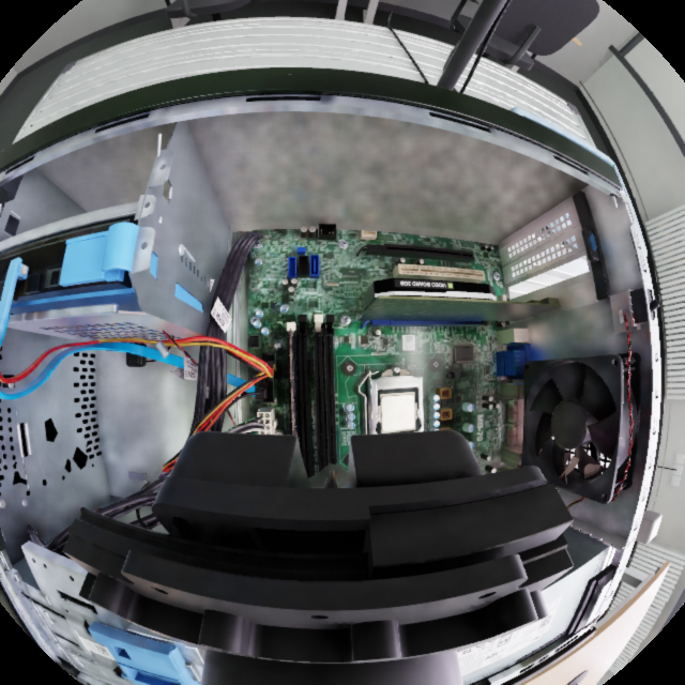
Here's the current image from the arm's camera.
depth at the cable located at (x=201, y=340) = 6.8 in
the cpu chip located at (x=393, y=402) to point (x=361, y=185) straight line = 6.5 in
point (x=414, y=397) to the cable located at (x=201, y=340) dist = 6.6 in
